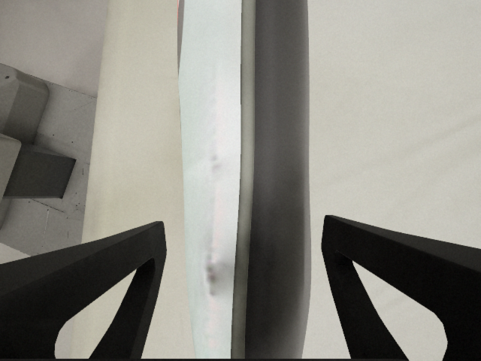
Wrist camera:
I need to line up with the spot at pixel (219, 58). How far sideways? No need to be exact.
left: 1cm
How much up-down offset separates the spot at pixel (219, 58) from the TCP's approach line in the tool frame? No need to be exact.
up: 6cm
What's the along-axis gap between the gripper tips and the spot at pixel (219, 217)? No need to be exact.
1cm
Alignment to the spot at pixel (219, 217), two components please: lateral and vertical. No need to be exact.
left: 1cm, up: 0cm
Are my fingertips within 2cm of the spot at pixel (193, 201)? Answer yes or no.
no
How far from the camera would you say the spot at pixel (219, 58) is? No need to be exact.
12cm
